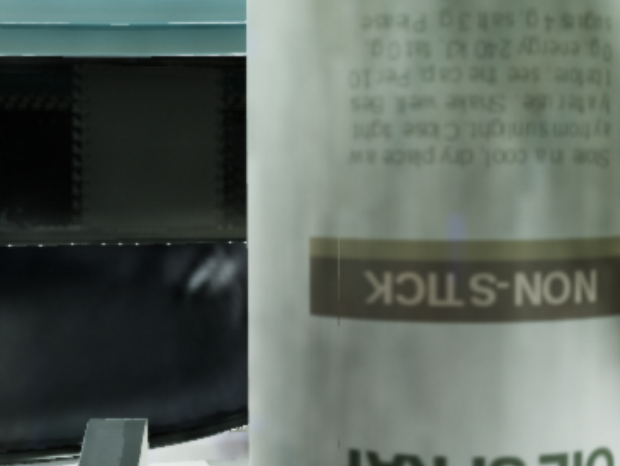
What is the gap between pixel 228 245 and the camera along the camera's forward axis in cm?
43.9

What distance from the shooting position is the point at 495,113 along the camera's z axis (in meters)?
0.14

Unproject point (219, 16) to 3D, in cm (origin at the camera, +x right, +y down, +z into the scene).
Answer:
(-2.1, -5.0, 28.7)

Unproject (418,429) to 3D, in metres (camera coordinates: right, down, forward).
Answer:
(0.012, 0.022, 0.140)

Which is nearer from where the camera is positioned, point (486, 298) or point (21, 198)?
point (486, 298)

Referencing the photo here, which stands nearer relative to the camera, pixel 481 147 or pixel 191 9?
pixel 481 147

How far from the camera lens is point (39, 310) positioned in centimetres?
37.4

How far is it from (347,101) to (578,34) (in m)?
0.03

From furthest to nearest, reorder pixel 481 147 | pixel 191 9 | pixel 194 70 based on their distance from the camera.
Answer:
pixel 194 70
pixel 191 9
pixel 481 147

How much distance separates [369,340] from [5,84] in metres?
0.18

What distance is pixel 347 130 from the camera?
14.2cm

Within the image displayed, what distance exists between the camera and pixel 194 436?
0.39 metres

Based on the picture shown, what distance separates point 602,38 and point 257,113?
0.04 m

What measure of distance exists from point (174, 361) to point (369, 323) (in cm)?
26.1

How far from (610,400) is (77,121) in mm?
188

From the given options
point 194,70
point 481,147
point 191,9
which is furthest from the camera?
point 194,70

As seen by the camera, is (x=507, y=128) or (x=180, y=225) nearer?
(x=507, y=128)

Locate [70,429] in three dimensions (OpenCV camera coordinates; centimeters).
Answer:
(-7.1, 5.8, 36.7)

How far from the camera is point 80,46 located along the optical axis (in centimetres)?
29.1

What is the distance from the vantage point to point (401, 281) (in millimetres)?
140

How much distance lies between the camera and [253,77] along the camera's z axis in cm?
15.6

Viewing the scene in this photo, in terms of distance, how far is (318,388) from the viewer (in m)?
0.15
